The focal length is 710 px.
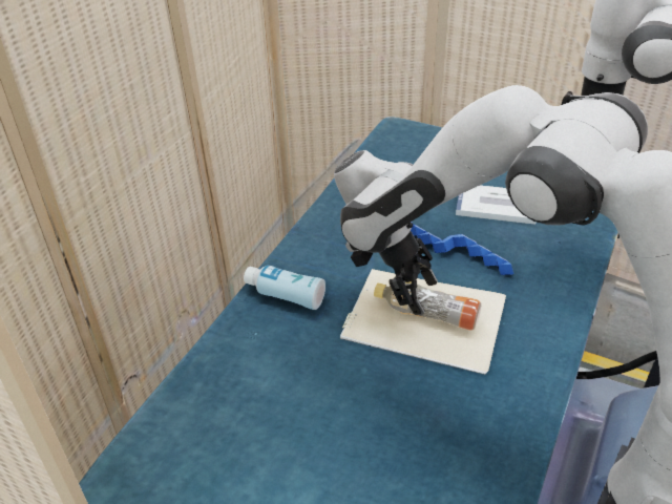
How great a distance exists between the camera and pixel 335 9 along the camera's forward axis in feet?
6.816

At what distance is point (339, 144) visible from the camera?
237.6 cm

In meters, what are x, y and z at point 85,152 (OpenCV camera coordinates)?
(-0.536, -0.212, 1.527)

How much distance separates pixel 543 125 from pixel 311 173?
160.9 cm

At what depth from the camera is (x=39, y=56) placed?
134.8 cm

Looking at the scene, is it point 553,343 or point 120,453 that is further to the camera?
point 553,343

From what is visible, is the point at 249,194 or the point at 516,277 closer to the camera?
the point at 516,277

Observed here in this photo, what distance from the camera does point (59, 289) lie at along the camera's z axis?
5.163 ft

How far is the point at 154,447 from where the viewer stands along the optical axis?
48.92 inches

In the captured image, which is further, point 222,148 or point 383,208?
point 222,148

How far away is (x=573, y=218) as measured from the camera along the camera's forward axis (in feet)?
2.853

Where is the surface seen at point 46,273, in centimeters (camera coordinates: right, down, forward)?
(-61.7, 4.6, 152.2)

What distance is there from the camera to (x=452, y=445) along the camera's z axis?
1235 millimetres

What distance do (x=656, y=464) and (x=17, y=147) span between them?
48.54 inches

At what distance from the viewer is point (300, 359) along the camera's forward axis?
138.8 centimetres

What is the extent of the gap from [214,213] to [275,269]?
23.45 inches

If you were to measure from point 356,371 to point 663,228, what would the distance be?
0.681 metres
